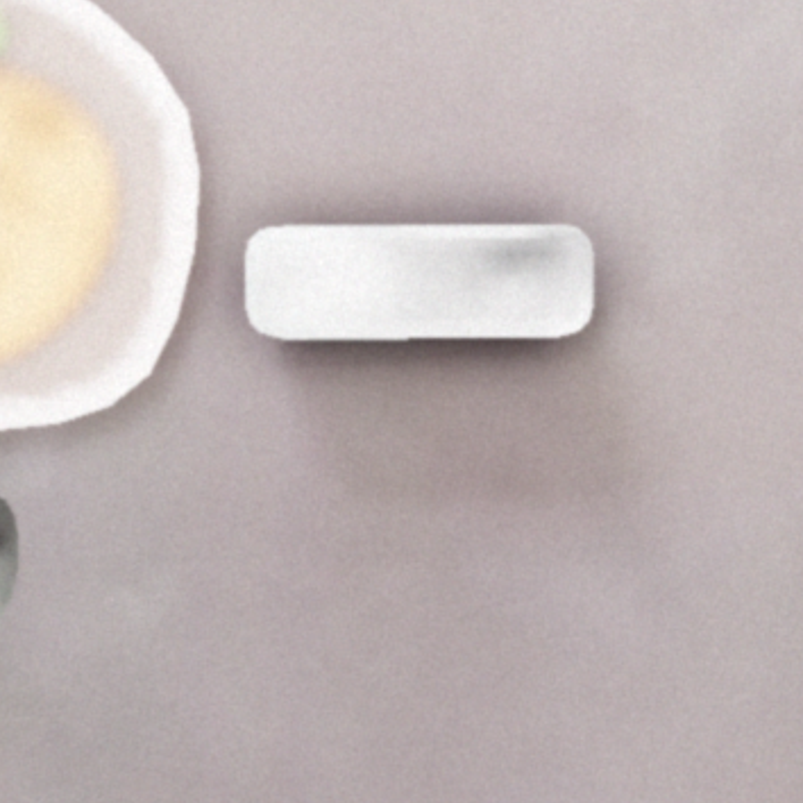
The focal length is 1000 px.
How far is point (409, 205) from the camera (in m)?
0.124
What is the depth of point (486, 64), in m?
0.123
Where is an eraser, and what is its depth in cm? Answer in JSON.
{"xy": [296, 266], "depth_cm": 11.2}
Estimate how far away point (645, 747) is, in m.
0.127
